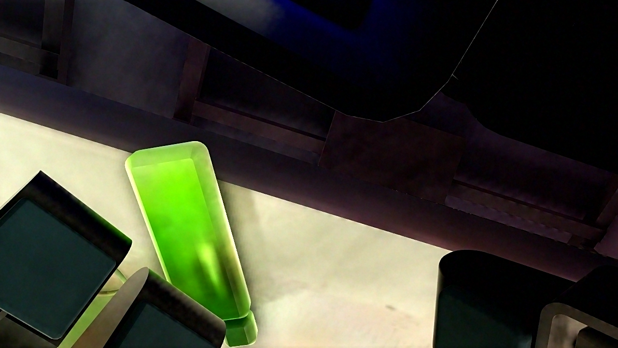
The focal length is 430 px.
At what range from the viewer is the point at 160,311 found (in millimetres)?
93

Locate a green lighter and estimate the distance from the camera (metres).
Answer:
(164, 180), 0.134 metres

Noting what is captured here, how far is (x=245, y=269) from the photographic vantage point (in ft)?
0.527

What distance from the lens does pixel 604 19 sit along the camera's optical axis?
46.3cm

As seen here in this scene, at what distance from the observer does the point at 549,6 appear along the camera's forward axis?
0.459 m

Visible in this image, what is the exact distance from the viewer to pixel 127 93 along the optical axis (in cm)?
89.5

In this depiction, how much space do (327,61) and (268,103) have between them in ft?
2.050

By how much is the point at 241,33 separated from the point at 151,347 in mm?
201

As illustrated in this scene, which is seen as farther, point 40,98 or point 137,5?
point 137,5

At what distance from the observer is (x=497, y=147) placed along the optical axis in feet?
3.049

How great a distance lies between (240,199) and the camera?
14.9 cm

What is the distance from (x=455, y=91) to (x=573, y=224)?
1.699 ft

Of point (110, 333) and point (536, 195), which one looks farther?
point (536, 195)

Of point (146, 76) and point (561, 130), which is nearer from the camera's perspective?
point (561, 130)

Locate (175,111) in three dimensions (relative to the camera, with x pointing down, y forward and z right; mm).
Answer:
(-126, 873, -271)

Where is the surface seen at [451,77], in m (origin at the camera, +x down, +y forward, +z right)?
(-0.148, 0.661, 0.219)

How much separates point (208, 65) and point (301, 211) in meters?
0.782

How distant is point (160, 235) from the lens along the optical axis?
0.142m
